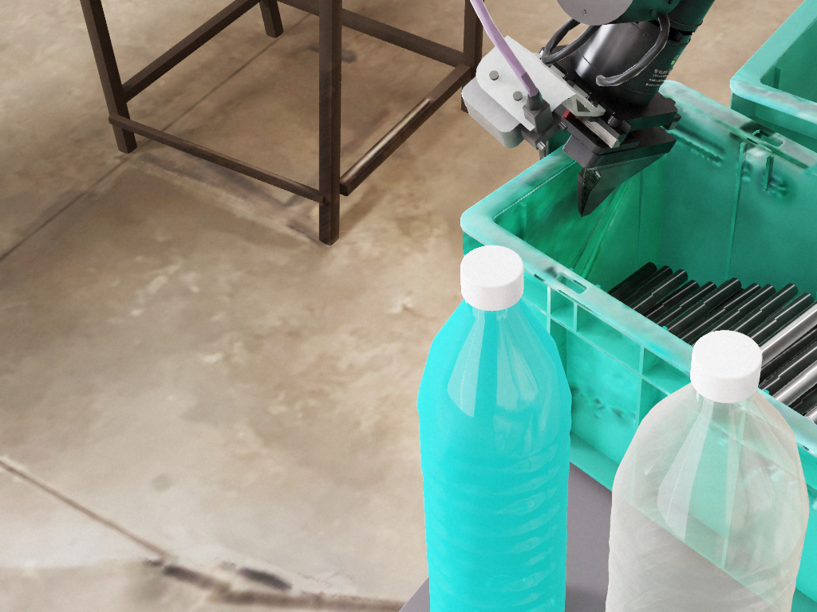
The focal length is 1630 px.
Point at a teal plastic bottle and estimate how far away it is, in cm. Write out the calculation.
Pixel: (483, 549)
Endpoints: (420, 455), (569, 455)
Apparent size = 569 - 420 = 149 px
Real size: about 7.8 cm
Distance = focal length * real size / apparent size = 1630 * 7.8 / 149 = 85.3 cm
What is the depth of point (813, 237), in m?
1.068
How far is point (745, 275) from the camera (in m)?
1.136
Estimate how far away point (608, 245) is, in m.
1.139
